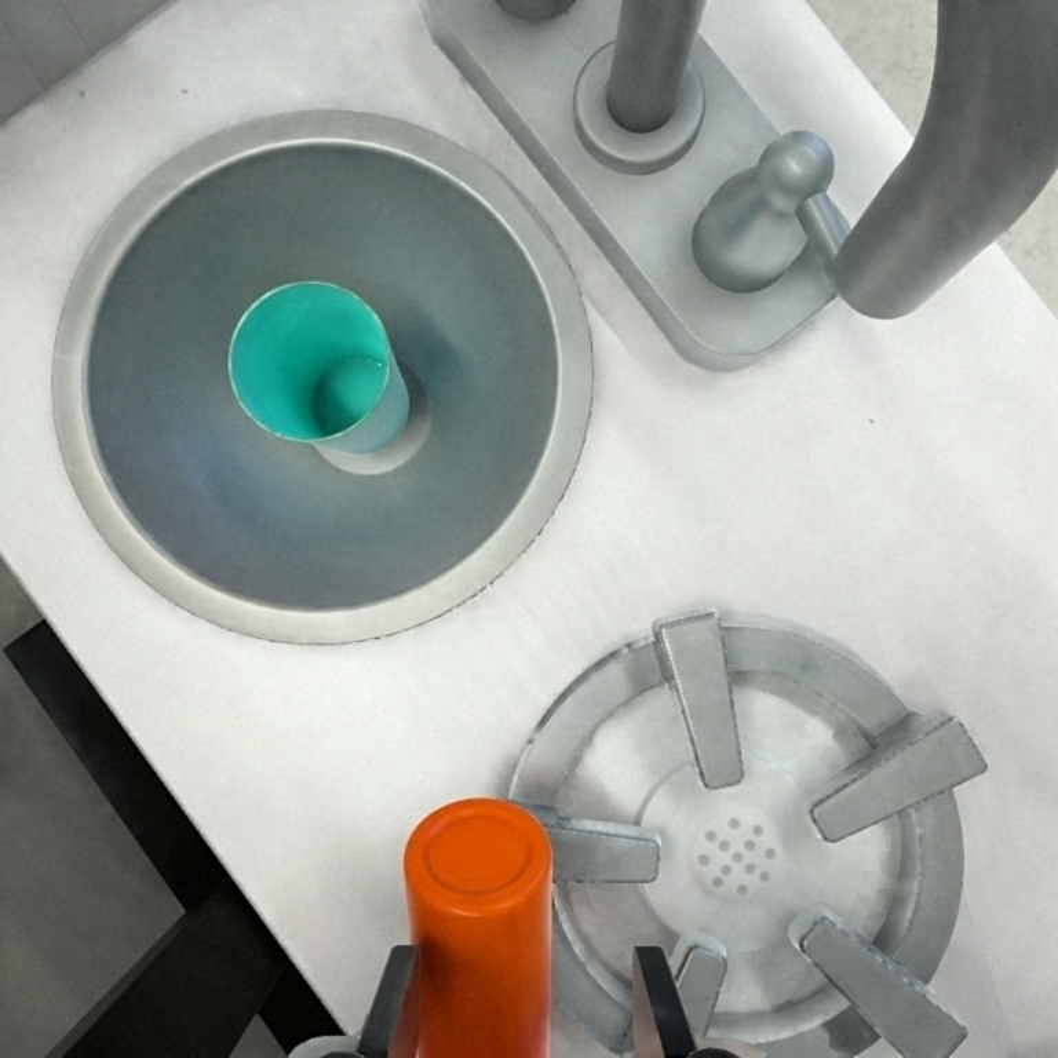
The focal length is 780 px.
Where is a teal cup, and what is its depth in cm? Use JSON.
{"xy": [345, 394], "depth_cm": 29.9}
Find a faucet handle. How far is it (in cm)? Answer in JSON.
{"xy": [745, 218], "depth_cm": 19.5}
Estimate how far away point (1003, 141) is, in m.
0.100
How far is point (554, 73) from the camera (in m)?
0.228
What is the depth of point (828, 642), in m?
0.236
